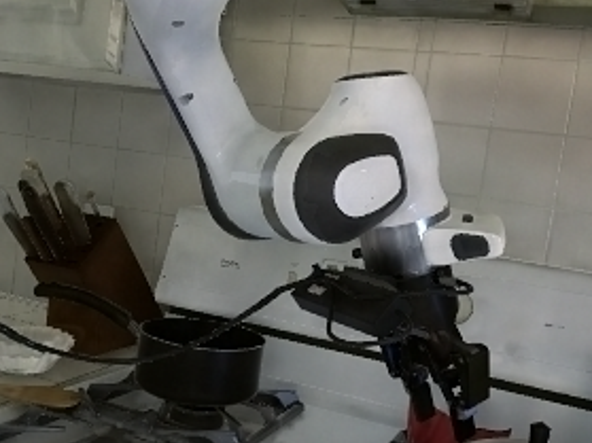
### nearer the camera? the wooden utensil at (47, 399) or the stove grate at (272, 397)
the wooden utensil

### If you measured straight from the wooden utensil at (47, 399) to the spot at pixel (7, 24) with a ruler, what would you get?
0.579 m

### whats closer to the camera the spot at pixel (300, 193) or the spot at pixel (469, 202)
the spot at pixel (300, 193)

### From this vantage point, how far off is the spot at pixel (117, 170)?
1.489 m

